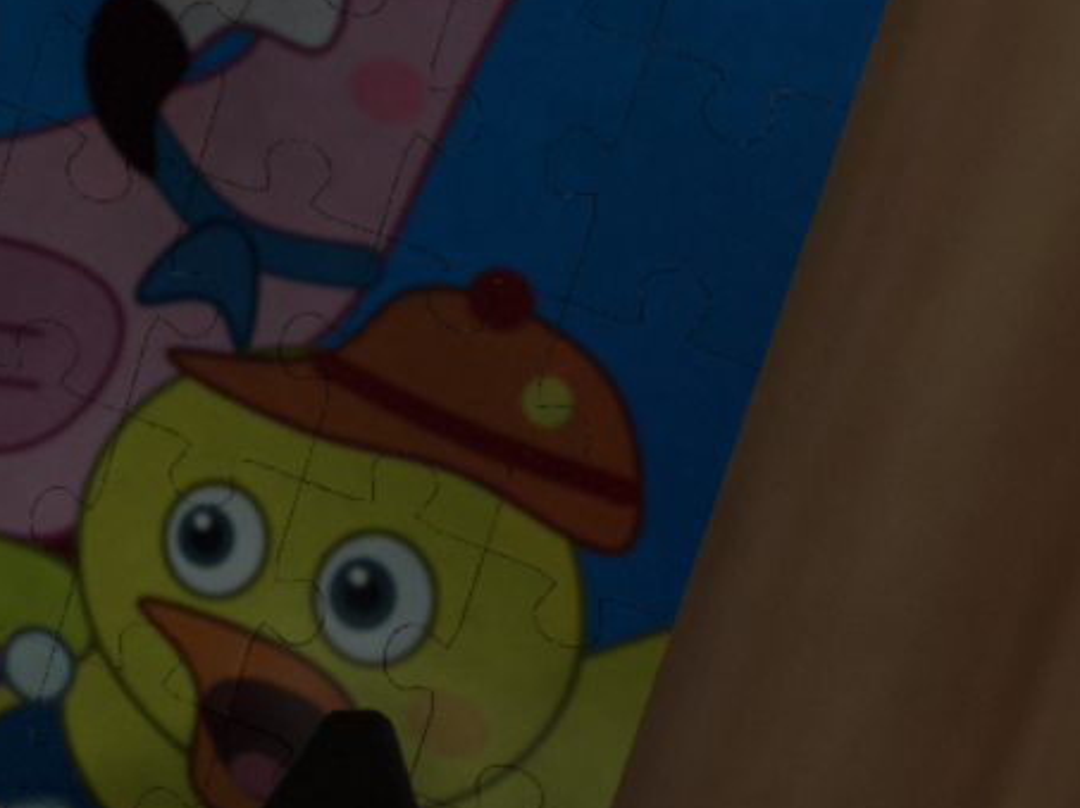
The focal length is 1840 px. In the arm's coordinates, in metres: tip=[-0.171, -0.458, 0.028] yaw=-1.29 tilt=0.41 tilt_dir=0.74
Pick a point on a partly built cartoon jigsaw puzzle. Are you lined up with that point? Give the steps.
Partly built cartoon jigsaw puzzle: pixel (284, 527)
Spot straight below the gripper: (389, 728)
Gap right in the picture ≈ -0.008 m
Gap up in the picture ≈ 0.015 m
Picture right, in the arm's axes = (cos(yaw), sin(yaw)) = (cos(-1.29), sin(-1.29)) = (0.277, -0.961)
Picture up, in the arm's axes = (-sin(yaw), cos(yaw)) = (0.961, 0.277)
Move = gap right * picture right + gap up * picture up = -0.008 * (0.277, -0.961) + 0.015 * (0.961, 0.277) = (0.012, 0.012) m
Goal = tip + move = (-0.171, -0.458) + (0.012, 0.012) = (-0.159, -0.446) m
Distance to move = sqrt(0.012^2 + 0.012^2) = 0.017 m
Lined up (within 0.02 m)? 0.017 < 0.02, so yes
